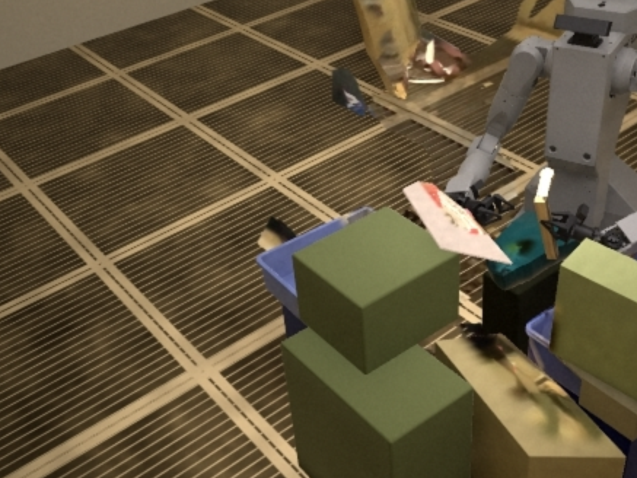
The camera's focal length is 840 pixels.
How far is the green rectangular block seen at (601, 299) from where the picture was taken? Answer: around 216 centimeters
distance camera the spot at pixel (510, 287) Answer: around 284 centimeters
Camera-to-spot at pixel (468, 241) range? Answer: around 235 centimeters
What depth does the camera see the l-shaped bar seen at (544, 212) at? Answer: around 258 centimeters
